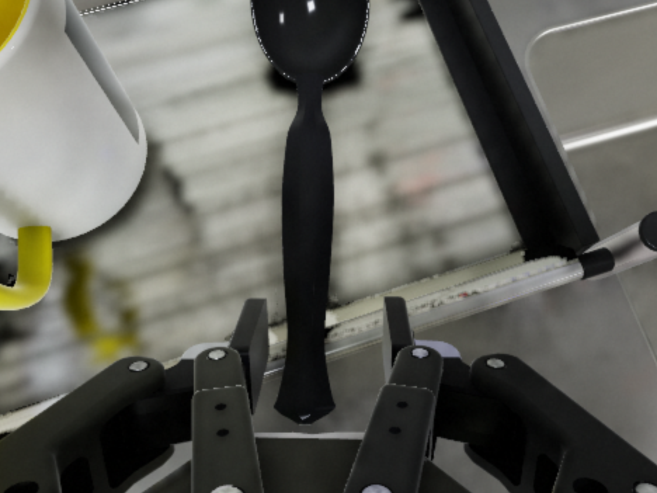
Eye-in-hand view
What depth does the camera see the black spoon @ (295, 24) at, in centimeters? 28.4 centimeters
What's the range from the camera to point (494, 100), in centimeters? 27.1 centimeters
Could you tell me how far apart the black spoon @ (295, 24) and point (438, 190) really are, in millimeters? 106 millimeters
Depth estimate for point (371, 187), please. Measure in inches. 10.5 inches
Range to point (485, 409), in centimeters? 13.7 centimeters
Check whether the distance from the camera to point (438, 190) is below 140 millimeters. no
